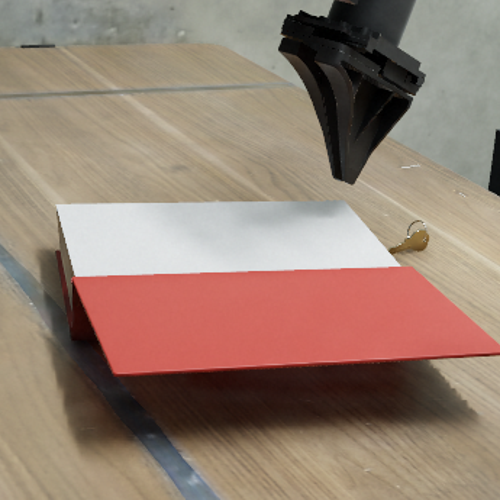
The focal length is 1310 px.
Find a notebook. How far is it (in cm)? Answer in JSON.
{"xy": [250, 265], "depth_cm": 89.6}
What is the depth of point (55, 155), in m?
1.203
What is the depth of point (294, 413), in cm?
77.7
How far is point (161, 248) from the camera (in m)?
0.909
